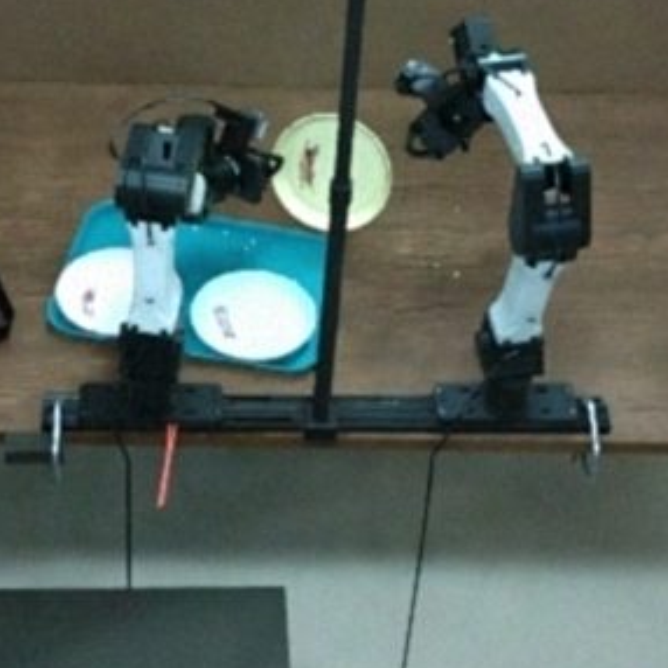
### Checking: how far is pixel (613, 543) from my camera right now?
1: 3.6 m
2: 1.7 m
1

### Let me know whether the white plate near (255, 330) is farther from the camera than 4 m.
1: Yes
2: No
2

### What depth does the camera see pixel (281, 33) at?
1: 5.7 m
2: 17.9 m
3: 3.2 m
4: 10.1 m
3

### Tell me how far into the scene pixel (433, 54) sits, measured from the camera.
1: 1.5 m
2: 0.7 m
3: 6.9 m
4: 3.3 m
4

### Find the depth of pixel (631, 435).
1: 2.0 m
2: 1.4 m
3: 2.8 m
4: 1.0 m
3

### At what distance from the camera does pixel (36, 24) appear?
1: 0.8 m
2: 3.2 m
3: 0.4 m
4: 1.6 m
2

